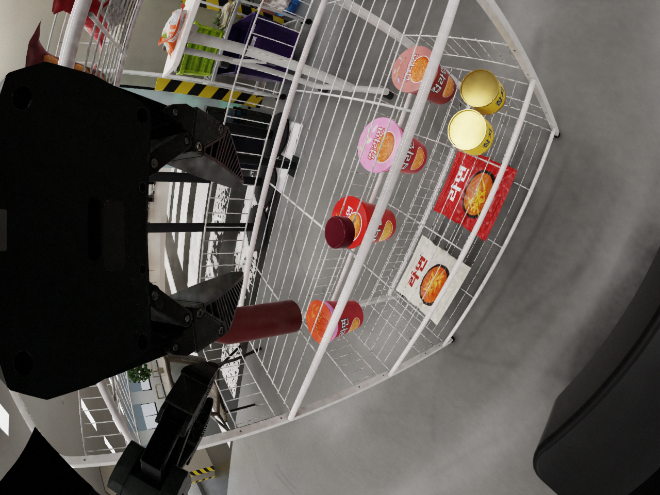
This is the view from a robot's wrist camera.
At what distance from the camera does the yellow tin near (x=476, y=139) appear? Give it in cm. Answer in a sentence.
The depth is 40.2 centimetres.
How far does the camera sit from the barrier post near (x=187, y=226)? Give it in cm. Tell me briefly.
Close to 151.5 centimetres.
From the camera's point of view, is the point at (x=617, y=138) or the white wire rack near (x=367, y=239) farther away? Tell me briefly.
The point at (x=617, y=138).
distance camera the point at (x=483, y=145)
Give it in cm. Answer in a sentence.
The camera is 40.3 centimetres from the point at (x=483, y=145).
Find the distance between the point at (x=483, y=440) and the camera. Give it in cm. Answer in a sentence.
I'd say 68.7 centimetres.
Tell me the distance from the camera to the point at (x=476, y=277). Give it in cm. Tell me briefly.
Roughly 75.5 centimetres.
